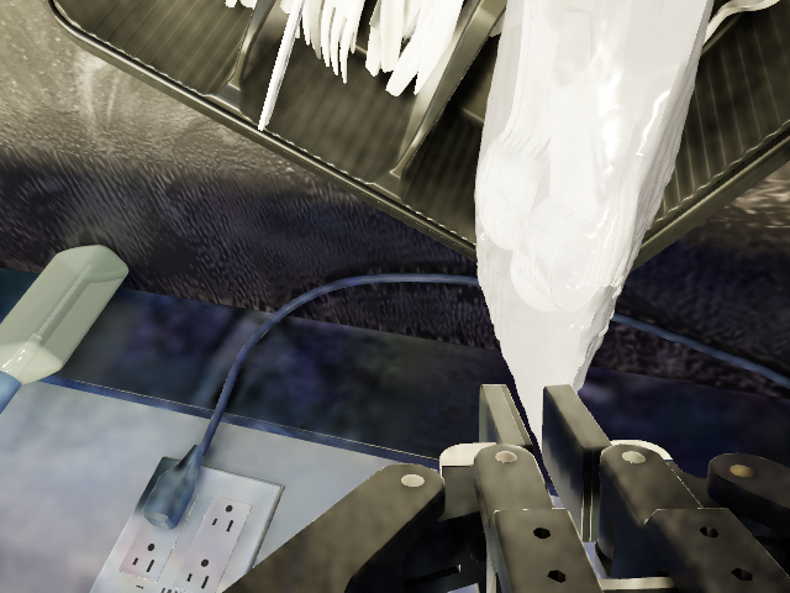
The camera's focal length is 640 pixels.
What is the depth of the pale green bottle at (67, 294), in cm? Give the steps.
True span ≈ 13.1 cm
Opposite edges: (10, 375), (102, 245)
Apparent span = √((102 − 10)² + (375 − 245)²) = 159 px
Depth = focal length × true span / apparent span = 640 × 13.1 / 159 = 52.7 cm
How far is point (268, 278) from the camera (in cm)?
54.9
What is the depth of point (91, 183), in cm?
51.5
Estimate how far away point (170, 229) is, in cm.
53.3
